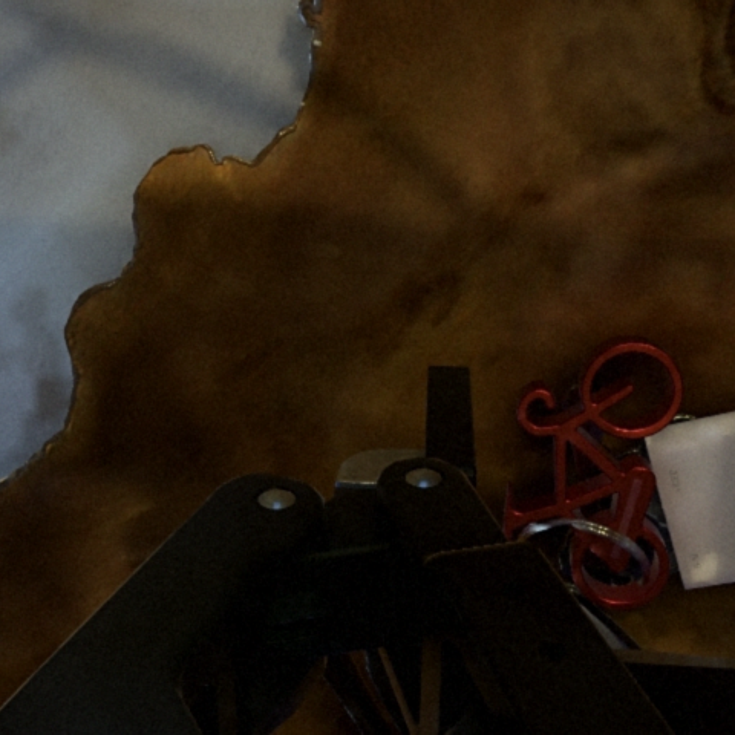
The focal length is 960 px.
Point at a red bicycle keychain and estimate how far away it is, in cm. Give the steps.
Location: (617, 487)
Edge pixels: (583, 596), (617, 336)
Size in the image = sqrt((617 - 583)^2 + (596 - 336)^2) = 262 px
True size: about 5.5 cm
Depth = focal length * true size / size in the image = 960 * 5.5 / 262 = 20.2 cm
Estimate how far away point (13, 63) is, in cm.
18.8
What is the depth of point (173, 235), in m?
0.152
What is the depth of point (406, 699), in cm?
11.7
